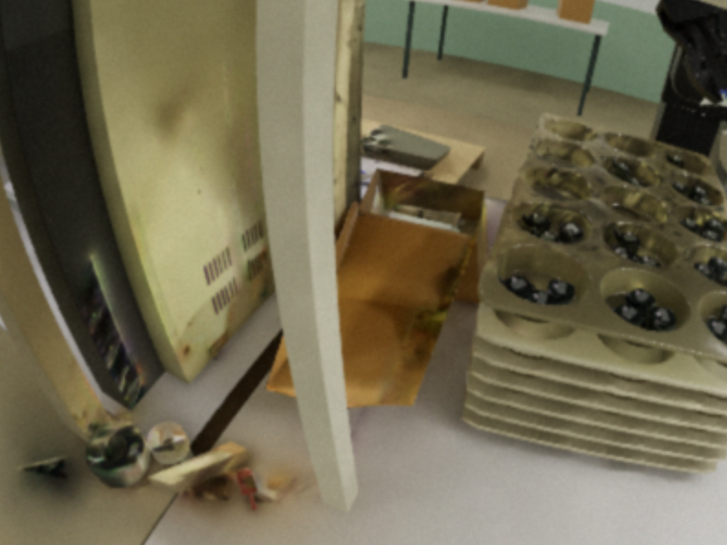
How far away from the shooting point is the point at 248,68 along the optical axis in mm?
594

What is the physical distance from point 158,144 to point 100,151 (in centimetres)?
6.9

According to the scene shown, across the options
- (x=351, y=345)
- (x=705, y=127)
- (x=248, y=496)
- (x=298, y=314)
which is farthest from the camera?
(x=705, y=127)

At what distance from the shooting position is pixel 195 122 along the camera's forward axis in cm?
54.6

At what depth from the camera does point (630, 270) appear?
0.494 meters

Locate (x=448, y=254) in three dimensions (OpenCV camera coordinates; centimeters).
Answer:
(12.2, -2.6, 69.7)

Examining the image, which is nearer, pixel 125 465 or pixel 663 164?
pixel 125 465

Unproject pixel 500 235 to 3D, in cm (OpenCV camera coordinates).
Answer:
(15.5, -4.2, 54.6)

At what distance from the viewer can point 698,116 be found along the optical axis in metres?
0.930

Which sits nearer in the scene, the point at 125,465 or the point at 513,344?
the point at 513,344

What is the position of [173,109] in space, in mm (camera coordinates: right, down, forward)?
(-220, -174, 509)

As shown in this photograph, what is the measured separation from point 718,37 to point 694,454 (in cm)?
55.2

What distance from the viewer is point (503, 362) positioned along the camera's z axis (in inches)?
19.18

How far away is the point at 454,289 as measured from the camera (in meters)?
0.660

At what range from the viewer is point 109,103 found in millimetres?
430

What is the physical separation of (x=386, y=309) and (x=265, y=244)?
9.01 inches

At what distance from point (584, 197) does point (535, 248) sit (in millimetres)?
209

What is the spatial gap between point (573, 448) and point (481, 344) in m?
0.183

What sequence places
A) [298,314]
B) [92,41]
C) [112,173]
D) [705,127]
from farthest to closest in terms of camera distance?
[705,127] → [112,173] → [92,41] → [298,314]

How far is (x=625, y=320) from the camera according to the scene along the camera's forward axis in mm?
444

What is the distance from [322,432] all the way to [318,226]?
0.207 meters

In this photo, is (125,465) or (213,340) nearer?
(125,465)

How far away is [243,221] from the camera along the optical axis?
68.7 centimetres
